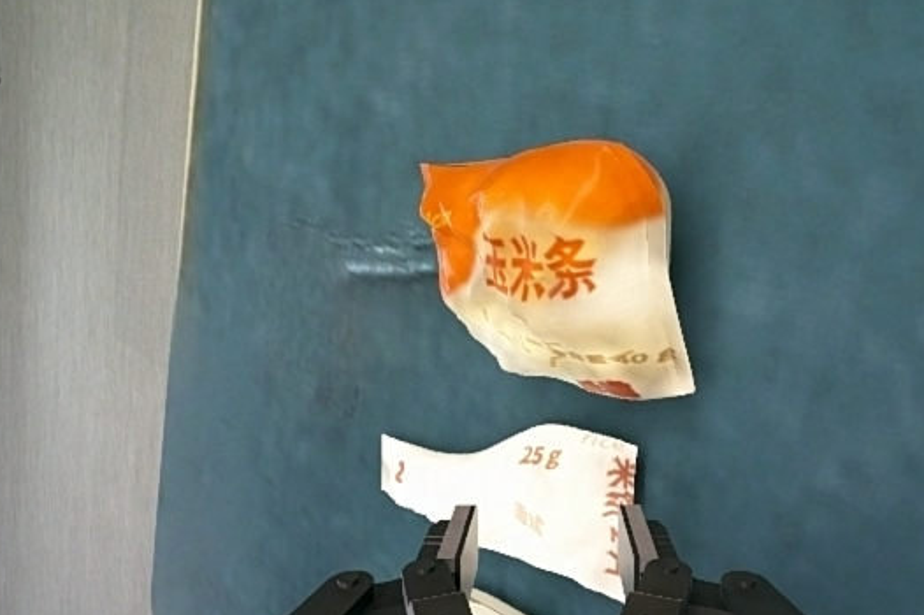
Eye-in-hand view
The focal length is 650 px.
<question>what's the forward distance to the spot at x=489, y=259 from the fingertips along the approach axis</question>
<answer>1.7 centimeters in the pointing direction.</answer>
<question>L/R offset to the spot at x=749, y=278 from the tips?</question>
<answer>That's 7.1 centimeters to the right.</answer>
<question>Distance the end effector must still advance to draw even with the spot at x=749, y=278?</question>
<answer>3.1 centimeters more.</answer>
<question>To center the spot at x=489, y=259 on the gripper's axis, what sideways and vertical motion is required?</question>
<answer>Move the gripper 1.9 centimeters to the left and 8.9 centimeters up.</answer>
